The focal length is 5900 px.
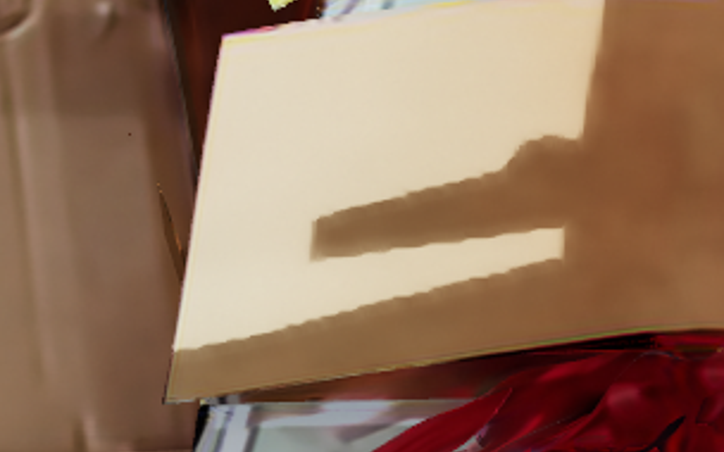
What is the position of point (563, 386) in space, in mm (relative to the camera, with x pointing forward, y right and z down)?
(1877, 64, 51)

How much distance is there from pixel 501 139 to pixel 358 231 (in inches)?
2.27

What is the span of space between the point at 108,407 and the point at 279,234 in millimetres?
334

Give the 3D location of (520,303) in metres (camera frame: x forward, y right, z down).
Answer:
(1.880, 0.050, 0.025)

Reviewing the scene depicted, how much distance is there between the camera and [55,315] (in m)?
2.238

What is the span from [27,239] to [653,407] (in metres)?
0.442

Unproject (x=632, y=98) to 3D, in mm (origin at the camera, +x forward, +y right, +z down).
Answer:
(1940, 89, -42)

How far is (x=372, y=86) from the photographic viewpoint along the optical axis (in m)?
1.980

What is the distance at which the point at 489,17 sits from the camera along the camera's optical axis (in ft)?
6.539

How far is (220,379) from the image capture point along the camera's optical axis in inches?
74.73

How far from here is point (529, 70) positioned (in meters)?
1.965

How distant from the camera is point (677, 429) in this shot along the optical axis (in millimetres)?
1840

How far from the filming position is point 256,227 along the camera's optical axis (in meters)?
1.945

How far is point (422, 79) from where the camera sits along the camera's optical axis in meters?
1.976

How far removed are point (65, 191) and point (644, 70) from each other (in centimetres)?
33.1

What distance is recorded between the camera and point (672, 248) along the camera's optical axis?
187.8 centimetres
